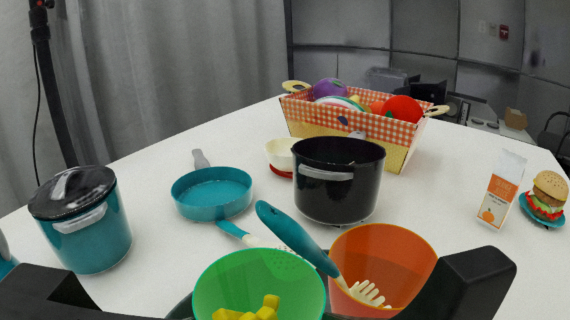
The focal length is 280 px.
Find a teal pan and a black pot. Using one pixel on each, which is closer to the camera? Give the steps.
Teal pan: at (223, 192), depth ≈ 40.9 cm
Black pot: at (332, 192), depth ≈ 29.1 cm
Compare the depths: 29.1 < 40.9
Closer: black pot
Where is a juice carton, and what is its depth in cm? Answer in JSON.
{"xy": [510, 169], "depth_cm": 24.7}
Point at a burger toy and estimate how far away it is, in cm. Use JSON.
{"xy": [551, 197], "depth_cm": 24.6}
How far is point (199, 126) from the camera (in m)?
0.700
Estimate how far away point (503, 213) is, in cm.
25.8
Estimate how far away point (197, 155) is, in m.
0.481
